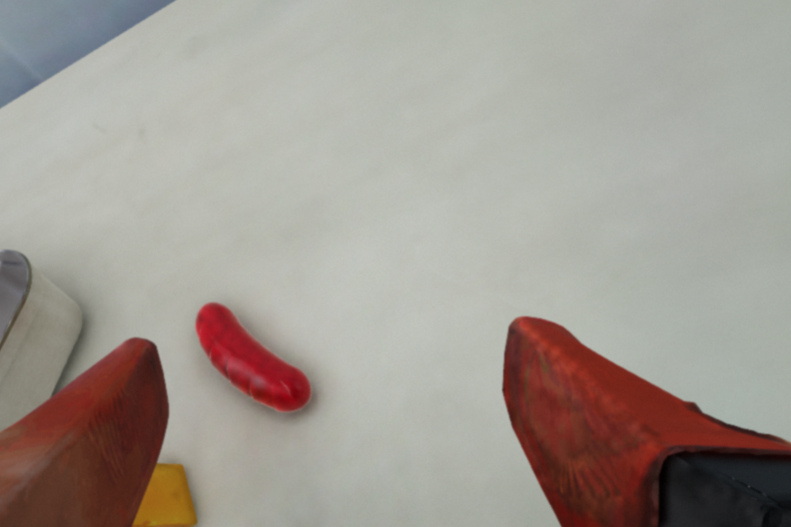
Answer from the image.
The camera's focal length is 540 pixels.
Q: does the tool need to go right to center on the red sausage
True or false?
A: false
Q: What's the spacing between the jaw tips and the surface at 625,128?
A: 28.6 cm
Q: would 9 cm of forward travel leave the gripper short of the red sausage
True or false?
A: true
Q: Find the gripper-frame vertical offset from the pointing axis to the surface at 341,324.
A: 9.5 cm down
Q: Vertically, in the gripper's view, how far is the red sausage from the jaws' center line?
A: 10.6 cm down
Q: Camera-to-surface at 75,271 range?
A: 42.8 cm
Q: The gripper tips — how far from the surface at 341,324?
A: 20.0 cm
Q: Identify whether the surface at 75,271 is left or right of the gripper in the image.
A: left
